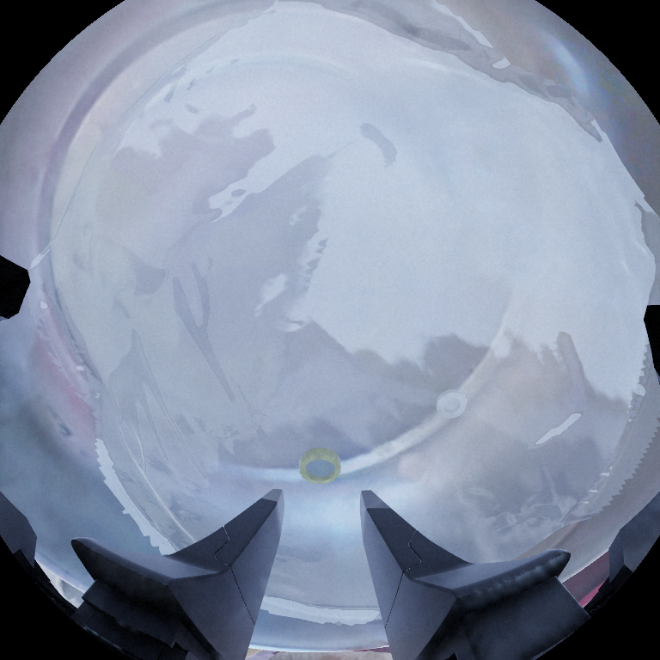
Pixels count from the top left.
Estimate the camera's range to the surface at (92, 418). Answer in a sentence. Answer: Looking through the camera, the surface at (92, 418) is about 0.100 m away.
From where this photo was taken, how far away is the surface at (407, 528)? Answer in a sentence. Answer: From the viewpoint of this photo, the surface at (407, 528) is 0.061 m away.
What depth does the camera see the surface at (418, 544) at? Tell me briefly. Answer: The surface at (418, 544) sits 0.053 m from the camera.
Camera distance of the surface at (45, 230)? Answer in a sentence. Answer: The photo places the surface at (45, 230) at a depth of 0.066 m.
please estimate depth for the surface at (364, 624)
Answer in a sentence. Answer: The surface at (364, 624) appears at a camera distance of 0.077 m.
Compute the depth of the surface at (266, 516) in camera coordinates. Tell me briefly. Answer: The surface at (266, 516) sits 0.070 m from the camera.
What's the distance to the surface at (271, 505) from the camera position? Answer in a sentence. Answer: The surface at (271, 505) lies at roughly 0.077 m from the camera.
